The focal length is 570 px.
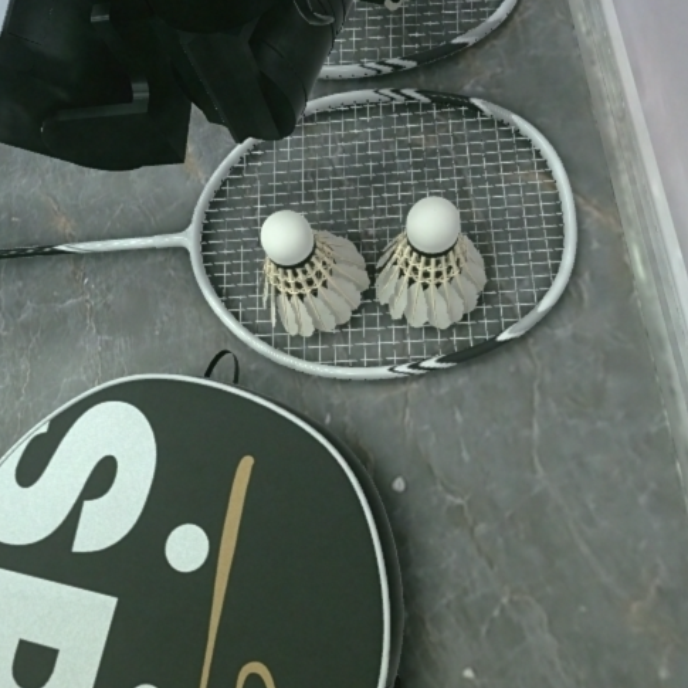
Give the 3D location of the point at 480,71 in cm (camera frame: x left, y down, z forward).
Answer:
(-9.4, -18.8, 38.8)

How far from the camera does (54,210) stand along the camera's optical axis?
40.4cm

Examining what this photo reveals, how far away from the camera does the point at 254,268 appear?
370mm

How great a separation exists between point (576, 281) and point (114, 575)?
0.30m

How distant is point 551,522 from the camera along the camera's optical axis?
305 mm

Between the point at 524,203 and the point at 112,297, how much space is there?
0.28 metres

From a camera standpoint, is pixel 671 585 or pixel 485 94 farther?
pixel 485 94

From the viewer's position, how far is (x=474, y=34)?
0.39m

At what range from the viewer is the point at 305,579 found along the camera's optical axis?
0.886 feet

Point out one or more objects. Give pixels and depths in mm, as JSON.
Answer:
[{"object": "white shuttlecock", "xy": [288, 226], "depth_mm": 274}, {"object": "badminton racket", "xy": [548, 155], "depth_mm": 355}]

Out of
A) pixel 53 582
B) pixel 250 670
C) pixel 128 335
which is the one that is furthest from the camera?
pixel 128 335

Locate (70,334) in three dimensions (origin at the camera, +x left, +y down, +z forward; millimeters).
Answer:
(182, -7, 375)

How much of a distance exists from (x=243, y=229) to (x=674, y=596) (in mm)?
319

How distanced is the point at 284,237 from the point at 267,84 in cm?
7.2

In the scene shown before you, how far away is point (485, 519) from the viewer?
0.31 meters

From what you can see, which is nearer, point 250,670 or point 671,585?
point 250,670

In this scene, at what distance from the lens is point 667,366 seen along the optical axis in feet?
1.08

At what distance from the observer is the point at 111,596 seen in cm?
28.1
